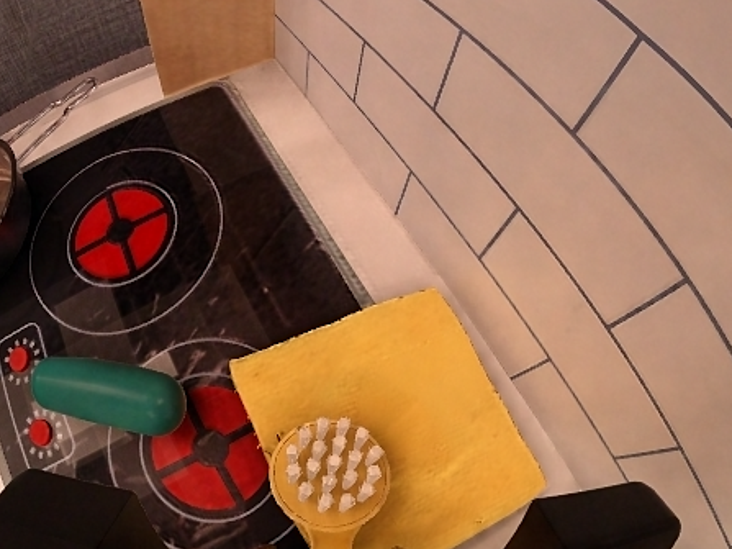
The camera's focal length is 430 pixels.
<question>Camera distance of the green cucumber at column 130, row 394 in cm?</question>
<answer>13.5</answer>
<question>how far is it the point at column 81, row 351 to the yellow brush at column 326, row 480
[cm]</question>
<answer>12.5</answer>
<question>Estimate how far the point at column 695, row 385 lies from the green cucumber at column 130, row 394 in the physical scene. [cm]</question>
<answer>18.5</answer>
